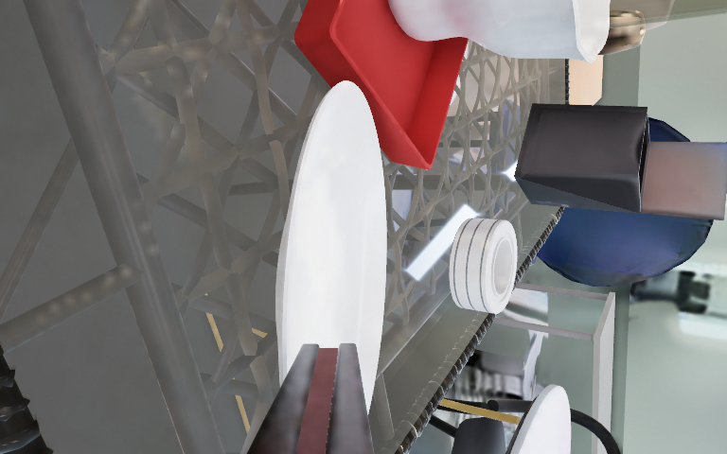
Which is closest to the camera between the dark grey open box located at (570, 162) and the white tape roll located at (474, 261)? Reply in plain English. The white tape roll.
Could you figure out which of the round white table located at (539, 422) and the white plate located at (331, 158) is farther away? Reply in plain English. The round white table lies farther out.
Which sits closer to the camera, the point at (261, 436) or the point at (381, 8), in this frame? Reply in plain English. The point at (261, 436) is closer.
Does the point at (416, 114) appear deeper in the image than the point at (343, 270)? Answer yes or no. Yes.
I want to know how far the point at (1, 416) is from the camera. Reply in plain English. 125 mm, roughly.
